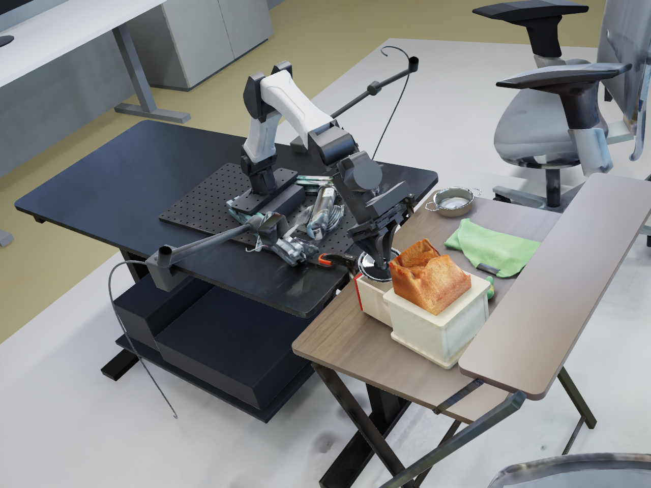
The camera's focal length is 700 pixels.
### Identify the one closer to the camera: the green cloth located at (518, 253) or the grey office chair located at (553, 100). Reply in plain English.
Going with the green cloth.

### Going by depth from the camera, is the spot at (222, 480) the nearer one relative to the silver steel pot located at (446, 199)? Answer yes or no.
no

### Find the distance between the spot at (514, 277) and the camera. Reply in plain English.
Roughly 1.48 meters.

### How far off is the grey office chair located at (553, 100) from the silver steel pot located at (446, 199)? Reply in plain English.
Around 0.90 meters, point to point.

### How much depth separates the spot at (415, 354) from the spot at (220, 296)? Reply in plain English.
That's about 1.01 meters.

